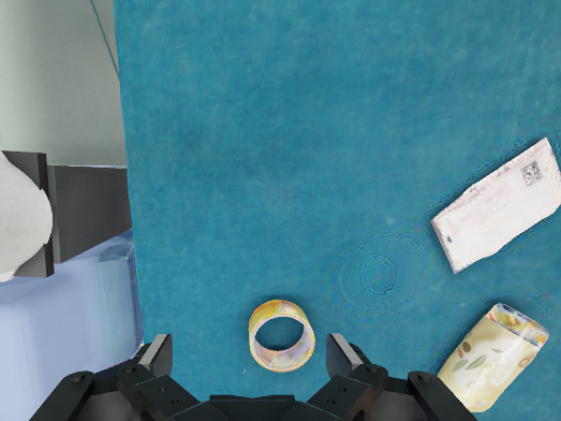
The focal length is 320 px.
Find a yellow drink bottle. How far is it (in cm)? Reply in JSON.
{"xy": [482, 365], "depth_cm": 45.2}
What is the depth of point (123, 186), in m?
0.71
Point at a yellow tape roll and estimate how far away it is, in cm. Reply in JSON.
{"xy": [276, 308], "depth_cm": 45.2}
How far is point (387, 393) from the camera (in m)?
0.13
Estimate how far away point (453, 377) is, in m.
0.47
